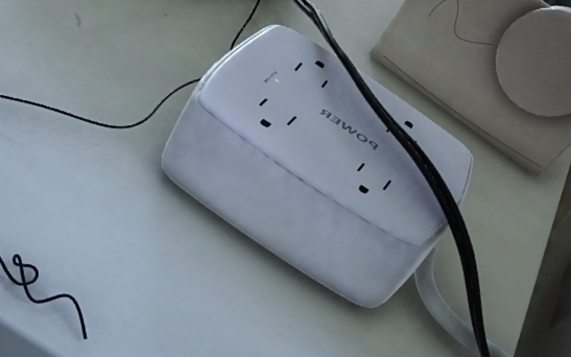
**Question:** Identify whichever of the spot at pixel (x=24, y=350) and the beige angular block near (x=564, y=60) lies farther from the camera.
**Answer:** the beige angular block near (x=564, y=60)

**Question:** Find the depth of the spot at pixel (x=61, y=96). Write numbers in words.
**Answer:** twenty inches

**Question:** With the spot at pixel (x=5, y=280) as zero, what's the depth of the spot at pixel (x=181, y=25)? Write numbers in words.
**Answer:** seven inches

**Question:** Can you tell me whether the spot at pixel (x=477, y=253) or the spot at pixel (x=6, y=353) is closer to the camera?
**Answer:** the spot at pixel (x=6, y=353)

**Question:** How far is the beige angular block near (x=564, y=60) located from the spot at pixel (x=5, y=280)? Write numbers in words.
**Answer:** twelve inches

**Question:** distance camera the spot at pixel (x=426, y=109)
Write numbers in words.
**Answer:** twenty-five inches

